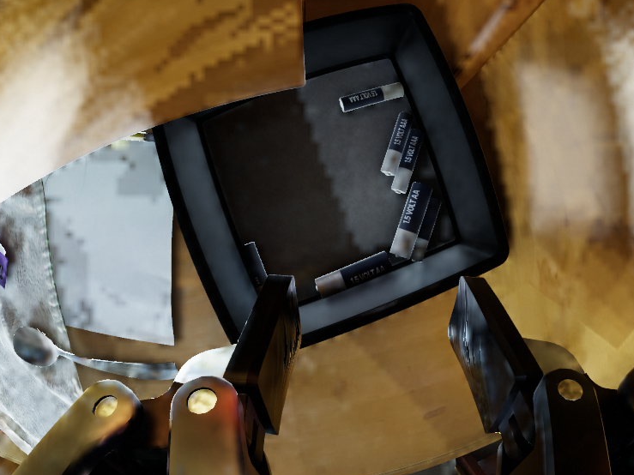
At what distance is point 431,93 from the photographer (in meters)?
0.166

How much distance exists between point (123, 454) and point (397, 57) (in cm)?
23.7

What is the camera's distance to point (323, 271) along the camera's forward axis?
0.204 m

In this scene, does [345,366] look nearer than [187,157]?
No

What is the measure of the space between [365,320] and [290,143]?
0.395ft

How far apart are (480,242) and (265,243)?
0.140m

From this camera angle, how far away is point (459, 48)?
0.465 ft

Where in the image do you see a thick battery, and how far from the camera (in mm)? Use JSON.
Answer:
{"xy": [418, 205], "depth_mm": 186}

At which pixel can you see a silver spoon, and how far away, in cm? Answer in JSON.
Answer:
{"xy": [33, 347], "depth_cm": 20.7}

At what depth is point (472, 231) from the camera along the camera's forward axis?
18.1 cm

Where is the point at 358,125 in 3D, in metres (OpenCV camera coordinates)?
(0.026, -0.075, 0.195)

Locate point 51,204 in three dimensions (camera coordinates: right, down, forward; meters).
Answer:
(-0.257, -0.031, 0.219)

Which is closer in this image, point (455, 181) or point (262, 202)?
point (455, 181)

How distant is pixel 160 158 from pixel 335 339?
0.542 ft

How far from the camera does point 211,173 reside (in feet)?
0.644

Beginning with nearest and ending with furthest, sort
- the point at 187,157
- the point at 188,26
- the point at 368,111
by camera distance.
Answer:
1. the point at 188,26
2. the point at 187,157
3. the point at 368,111

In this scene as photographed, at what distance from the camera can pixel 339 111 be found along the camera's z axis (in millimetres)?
194

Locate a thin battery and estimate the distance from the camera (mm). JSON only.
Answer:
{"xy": [251, 264], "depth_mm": 194}

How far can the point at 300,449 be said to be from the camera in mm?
208

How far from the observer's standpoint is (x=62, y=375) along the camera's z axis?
0.658 feet
